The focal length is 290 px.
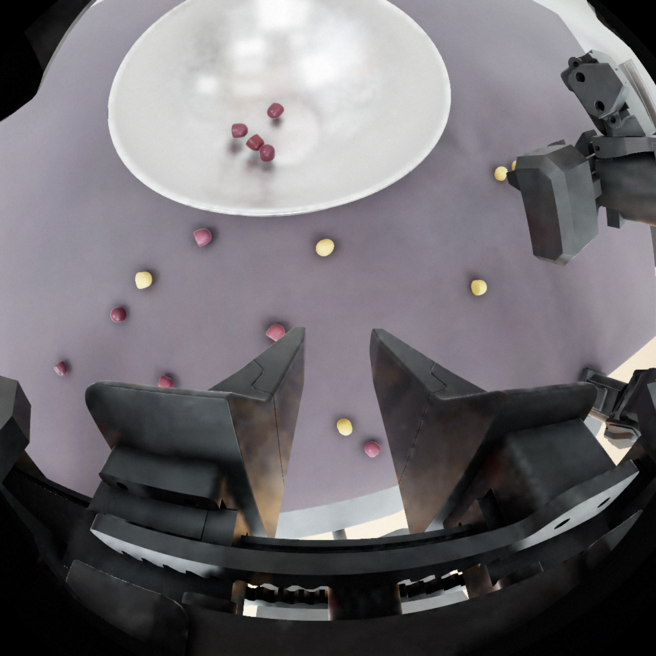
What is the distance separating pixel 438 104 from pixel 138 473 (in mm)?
215

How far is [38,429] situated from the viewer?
20.2 cm

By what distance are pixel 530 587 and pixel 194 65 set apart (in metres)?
0.294

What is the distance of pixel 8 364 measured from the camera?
0.616 ft

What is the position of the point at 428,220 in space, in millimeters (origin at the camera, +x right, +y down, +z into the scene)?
(86, -92, 228)

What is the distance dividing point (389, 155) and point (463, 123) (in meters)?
0.138

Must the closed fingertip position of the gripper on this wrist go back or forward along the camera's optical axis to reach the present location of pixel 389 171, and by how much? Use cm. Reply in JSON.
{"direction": "forward", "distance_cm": 4.6}

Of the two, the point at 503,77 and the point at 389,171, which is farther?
the point at 503,77

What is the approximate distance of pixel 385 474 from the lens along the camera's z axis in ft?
0.831

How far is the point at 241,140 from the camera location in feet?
0.651

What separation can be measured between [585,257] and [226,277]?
1.333 ft

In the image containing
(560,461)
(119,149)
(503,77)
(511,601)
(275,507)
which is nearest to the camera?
(511,601)

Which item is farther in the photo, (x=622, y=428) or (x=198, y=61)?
(x=622, y=428)

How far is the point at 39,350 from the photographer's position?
0.637 ft

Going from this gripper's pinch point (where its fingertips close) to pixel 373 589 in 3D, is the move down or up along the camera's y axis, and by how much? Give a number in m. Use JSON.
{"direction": "down", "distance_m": 0.035}

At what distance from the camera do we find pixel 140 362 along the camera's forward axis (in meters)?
0.212

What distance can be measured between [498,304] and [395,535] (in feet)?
2.122

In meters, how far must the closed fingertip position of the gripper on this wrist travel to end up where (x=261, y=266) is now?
0.128

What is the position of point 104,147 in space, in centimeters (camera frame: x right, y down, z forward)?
(-21.0, -16.9, 18.1)

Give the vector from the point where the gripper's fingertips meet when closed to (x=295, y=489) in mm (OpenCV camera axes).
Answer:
(-34, 145, 131)

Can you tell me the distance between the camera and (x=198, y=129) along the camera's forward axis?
0.579 ft

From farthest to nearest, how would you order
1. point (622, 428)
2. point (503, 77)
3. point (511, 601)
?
point (503, 77) → point (622, 428) → point (511, 601)

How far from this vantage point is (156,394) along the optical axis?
3.6cm

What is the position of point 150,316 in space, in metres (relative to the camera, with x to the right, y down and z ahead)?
(-0.145, -0.009, 0.209)

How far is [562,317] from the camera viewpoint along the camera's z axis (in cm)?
26.1

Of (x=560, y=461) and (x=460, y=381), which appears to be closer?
(x=560, y=461)

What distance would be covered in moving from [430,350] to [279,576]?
0.236 metres
